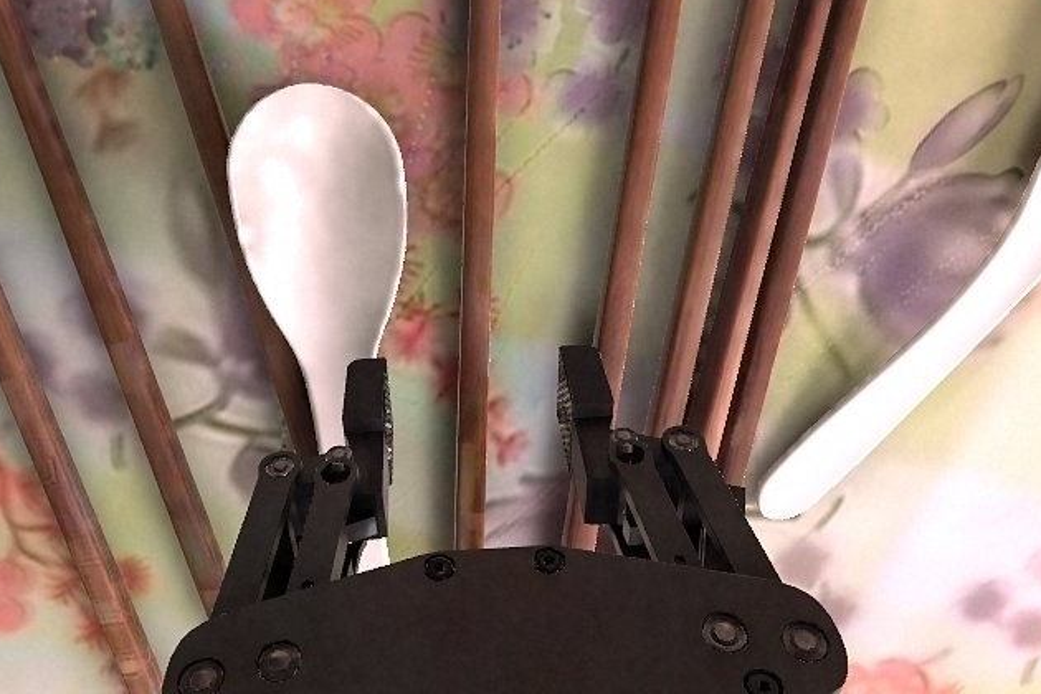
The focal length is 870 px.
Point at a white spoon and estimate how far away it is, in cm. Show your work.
Pixel: (334, 202)
Edge pixels: (252, 280), (404, 250)
Size in pixels = sqrt((404 - 252)**2 + (280 - 250)**2) = 155 px
Physical size ~ 3.5 cm
Depth = focal length * physical size / size in pixels = 870 * 3.5 / 155 = 19.6 cm
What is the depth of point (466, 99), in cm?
19.5
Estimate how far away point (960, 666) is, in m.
0.257
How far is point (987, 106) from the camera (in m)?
0.203
